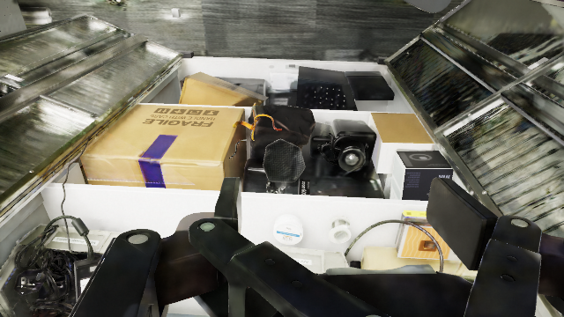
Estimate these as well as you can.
Q1. What distance separates the black boxy equipment at column 338, row 141 from the point at column 129, row 293?
A1. Best guess: 85.0 cm.

Q2. What distance separates the black case at column 366, row 89 from the empty spool at column 340, row 236?
A2. Best guess: 82.6 cm.

Q3. What distance separates the point at column 300, row 213 from the point at column 412, row 181?
A3. Best guess: 29.1 cm.

Q4. What distance separates the point at column 411, row 11 from the point at column 484, row 200?
A4. Best guess: 110.8 cm.

Q5. What distance separates the point at column 20, row 17 from the point at column 190, row 308?
A5. Best guess: 138.1 cm.

